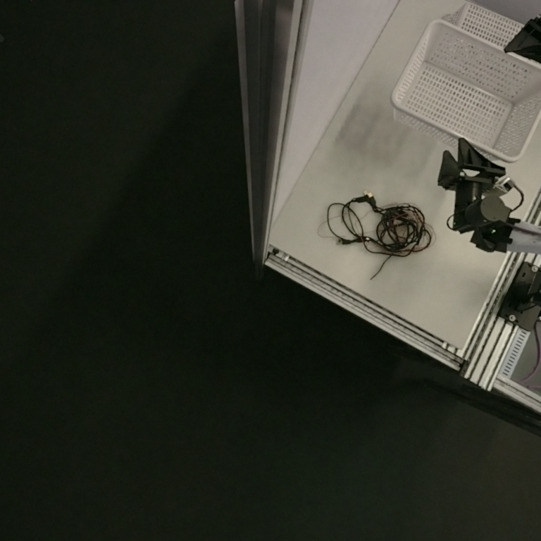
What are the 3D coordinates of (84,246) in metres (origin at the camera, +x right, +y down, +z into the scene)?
(-0.978, -0.124, 1.839)

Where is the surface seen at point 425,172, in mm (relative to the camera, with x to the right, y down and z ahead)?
(510, -324, 1151)

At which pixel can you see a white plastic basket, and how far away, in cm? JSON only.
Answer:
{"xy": [513, 156], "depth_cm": 87.3}

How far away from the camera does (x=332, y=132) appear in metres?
1.16

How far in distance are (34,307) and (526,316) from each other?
2.13 m

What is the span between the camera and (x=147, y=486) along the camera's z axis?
1712 mm

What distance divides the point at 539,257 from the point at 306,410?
1210mm

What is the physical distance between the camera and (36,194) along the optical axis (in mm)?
1863

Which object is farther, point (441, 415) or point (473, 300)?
point (441, 415)

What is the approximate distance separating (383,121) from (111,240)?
4.714 ft

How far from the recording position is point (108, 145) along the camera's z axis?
6.265 feet

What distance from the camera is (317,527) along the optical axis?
1.72 meters

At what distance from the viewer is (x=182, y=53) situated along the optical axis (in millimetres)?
1989

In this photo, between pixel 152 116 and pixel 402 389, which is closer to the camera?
pixel 402 389

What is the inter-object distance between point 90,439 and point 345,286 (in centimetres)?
150.8

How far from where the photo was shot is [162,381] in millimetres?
1773

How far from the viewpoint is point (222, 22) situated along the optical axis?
202.2 cm

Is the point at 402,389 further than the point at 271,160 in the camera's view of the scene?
Yes
